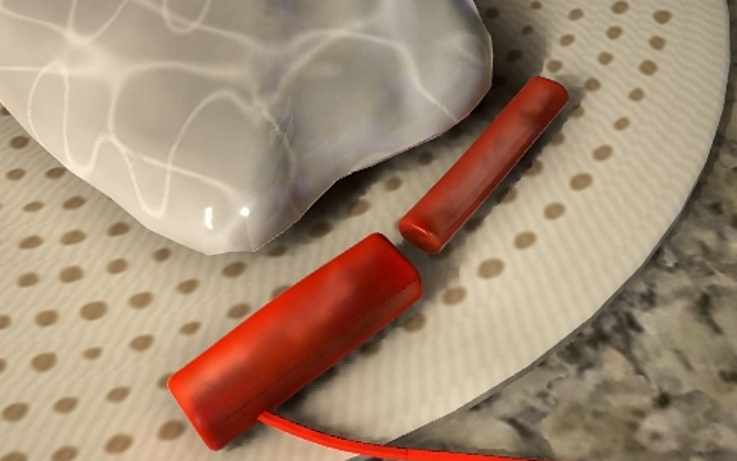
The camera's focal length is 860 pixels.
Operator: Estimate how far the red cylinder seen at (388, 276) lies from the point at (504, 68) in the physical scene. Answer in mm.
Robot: 92
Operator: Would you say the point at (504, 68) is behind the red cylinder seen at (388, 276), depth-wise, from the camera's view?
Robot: yes
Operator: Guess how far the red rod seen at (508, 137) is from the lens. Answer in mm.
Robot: 229
